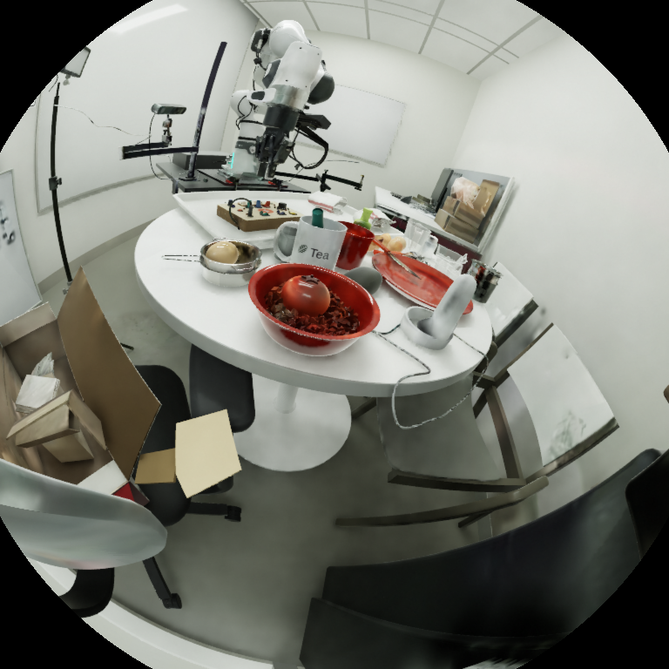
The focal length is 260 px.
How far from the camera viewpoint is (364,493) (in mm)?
867

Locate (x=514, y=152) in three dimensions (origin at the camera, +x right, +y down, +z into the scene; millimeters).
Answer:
(1278, -1291, 1235)

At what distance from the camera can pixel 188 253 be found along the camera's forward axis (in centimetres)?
41.7

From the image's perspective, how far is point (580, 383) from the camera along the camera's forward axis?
52.3 cm

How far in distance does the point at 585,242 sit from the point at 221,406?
1304 millimetres

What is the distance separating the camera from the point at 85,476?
0.253m

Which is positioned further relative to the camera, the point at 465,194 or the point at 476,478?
the point at 465,194

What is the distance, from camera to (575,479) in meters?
0.489

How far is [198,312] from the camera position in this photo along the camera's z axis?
1.011 ft

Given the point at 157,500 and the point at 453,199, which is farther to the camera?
the point at 453,199

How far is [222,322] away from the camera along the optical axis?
0.307 m

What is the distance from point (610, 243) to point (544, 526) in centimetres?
105.6

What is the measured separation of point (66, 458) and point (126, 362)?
263 mm

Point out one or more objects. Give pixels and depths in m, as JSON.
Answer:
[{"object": "white printed mug", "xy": [314, 251], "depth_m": 0.409}, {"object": "chair", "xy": [550, 371], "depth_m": 0.651}, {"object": "round metal cookware", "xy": [206, 272], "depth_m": 0.355}, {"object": "white handheld controller", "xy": [439, 336], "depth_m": 0.375}]

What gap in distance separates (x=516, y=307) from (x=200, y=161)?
5.704 ft

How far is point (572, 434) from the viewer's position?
1.536 feet

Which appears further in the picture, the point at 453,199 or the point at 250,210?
the point at 453,199

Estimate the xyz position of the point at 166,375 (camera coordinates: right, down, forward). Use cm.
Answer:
(-36.9, 8.9, 49.2)
